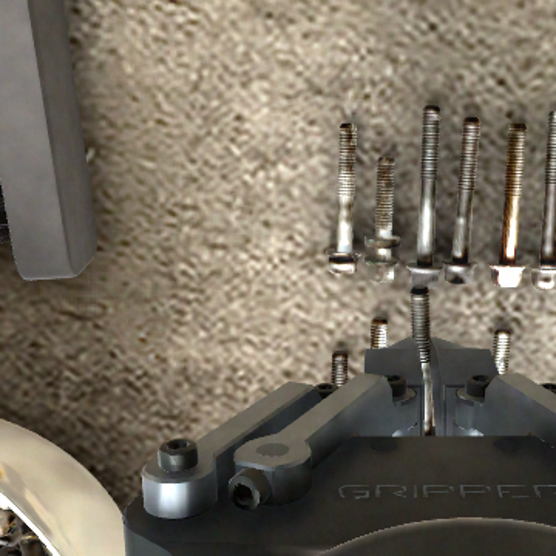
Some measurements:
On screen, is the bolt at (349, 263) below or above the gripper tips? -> above
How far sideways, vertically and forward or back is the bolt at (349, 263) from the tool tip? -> 0.8 inches to the left; 0.7 inches up; 0.7 inches forward
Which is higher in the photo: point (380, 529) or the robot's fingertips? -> the robot's fingertips
